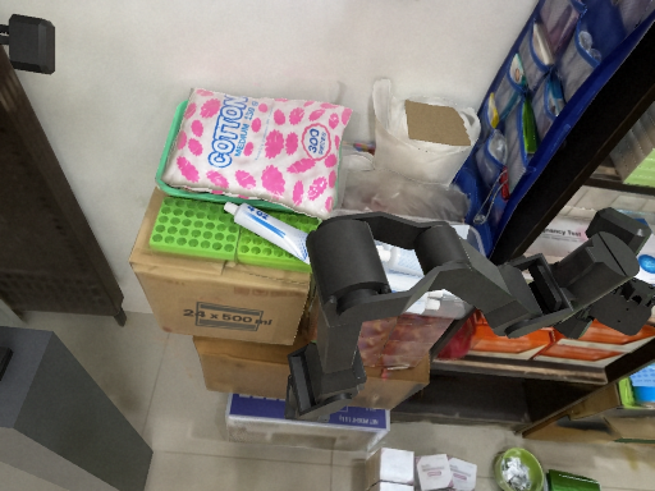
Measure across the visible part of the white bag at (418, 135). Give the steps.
True size ≈ 17.4 cm
Opposite edges: (374, 122), (470, 152)
Size in pixels = √((470 - 374)² + (152 - 122)²) = 101 px
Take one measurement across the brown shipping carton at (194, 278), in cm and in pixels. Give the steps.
True size ≈ 36.1 cm
Opposite edges: (134, 245), (295, 334)
Size in pixels = √((295 - 134)² + (334 - 245)²) = 184 px
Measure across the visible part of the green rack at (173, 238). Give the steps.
True size ≈ 14.3 cm
Opposite edges: (154, 224), (240, 237)
Size in pixels = √((240 - 154)² + (237 - 224)²) = 87 px
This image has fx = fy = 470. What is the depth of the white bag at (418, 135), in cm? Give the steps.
Depth = focal length · true size / size in pixels = 470 · 17.4 / 101 = 81.0 cm
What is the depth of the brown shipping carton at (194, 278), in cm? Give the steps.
Depth = focal length · true size / size in pixels = 470 · 36.1 / 184 = 92.2 cm
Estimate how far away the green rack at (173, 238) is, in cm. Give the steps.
Depth = focal length · true size / size in pixels = 470 · 14.3 / 87 = 77.3 cm
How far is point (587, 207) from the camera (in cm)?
84.6
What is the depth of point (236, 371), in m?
1.077
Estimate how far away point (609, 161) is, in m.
0.631
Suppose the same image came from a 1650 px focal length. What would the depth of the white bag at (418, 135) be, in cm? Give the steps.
Depth = focal length · true size / size in pixels = 1650 · 17.4 / 101 = 284.3 cm
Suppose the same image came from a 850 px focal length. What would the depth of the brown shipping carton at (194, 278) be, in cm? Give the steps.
Depth = focal length · true size / size in pixels = 850 · 36.1 / 184 = 166.8 cm
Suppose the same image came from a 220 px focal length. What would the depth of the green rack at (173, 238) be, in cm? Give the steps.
Depth = focal length · true size / size in pixels = 220 · 14.3 / 87 = 36.2 cm
